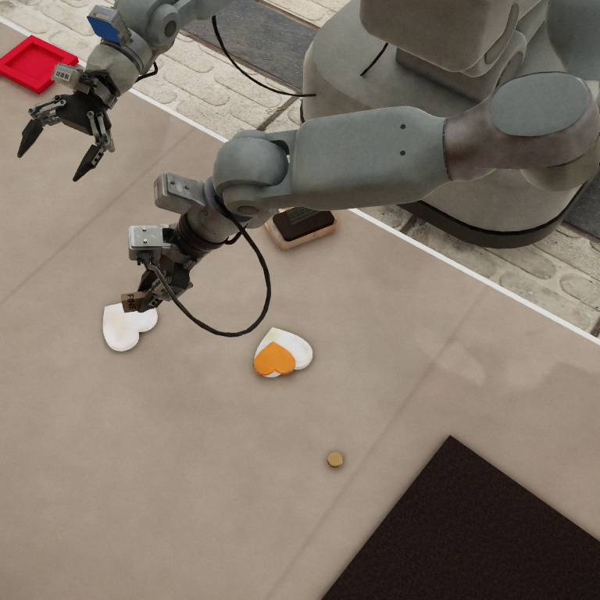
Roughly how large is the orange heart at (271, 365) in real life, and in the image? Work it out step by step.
Real size ≈ 5.3 cm
Opposite edges: (262, 374), (287, 350)
Size in pixels = √((287 - 262)² + (374 - 350)²) = 35 px
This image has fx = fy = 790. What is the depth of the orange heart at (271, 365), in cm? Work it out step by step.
Distance from the camera = focal length × real size / size in pixels = 790 × 5.3 / 35 = 119.6 cm
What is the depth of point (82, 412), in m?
1.122
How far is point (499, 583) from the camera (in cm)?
98.8
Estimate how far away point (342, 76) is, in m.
1.446
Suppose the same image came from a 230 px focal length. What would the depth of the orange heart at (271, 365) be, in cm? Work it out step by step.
Distance from the camera = focal length × real size / size in pixels = 230 × 5.3 / 35 = 34.8 cm
